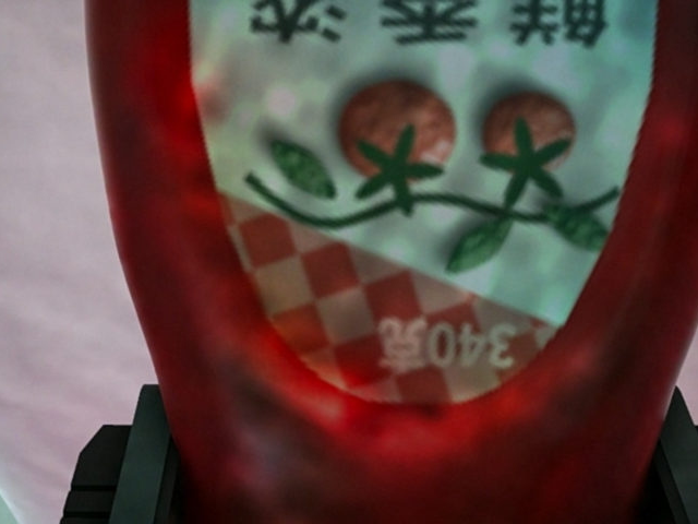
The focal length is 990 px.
From the camera, how far is the point at (28, 385)? [cm] Just the number. 28.8
Depth estimate for the point at (72, 15), please. [cm] Just the number. 20.6
Depth estimate for the point at (75, 444), please. [cm] Just the number. 30.7
Depth reading at the point at (585, 175)? [cm] Just the number. 10.6
